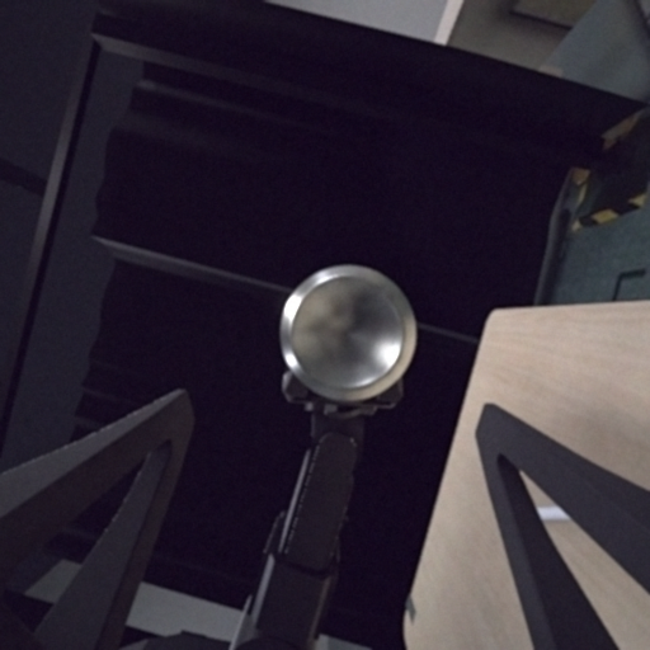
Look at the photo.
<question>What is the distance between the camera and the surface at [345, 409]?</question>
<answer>33.9 cm</answer>
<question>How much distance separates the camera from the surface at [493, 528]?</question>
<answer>43.9 cm</answer>
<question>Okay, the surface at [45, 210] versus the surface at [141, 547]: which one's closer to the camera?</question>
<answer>the surface at [141, 547]</answer>
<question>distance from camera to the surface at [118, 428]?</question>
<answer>7.9 cm</answer>
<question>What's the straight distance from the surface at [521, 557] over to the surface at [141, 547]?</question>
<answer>9.4 cm</answer>
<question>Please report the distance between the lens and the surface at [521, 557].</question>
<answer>8.4 cm</answer>
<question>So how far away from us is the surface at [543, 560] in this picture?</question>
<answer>8.1 cm</answer>
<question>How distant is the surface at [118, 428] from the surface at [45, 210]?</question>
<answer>166.4 cm</answer>
